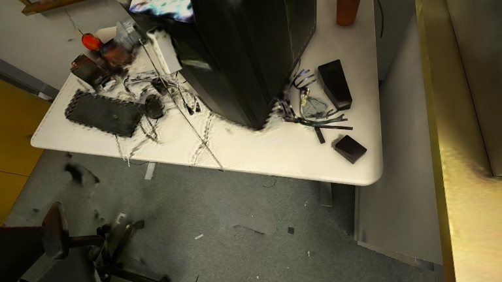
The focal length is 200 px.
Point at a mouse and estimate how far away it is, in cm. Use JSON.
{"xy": [153, 101], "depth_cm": 78.9}
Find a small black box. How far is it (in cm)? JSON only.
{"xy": [327, 74], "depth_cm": 60.0}
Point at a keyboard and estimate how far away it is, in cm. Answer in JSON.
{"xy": [107, 114], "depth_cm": 86.8}
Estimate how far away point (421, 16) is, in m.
0.45
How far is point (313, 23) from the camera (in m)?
0.66
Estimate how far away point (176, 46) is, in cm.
39.8
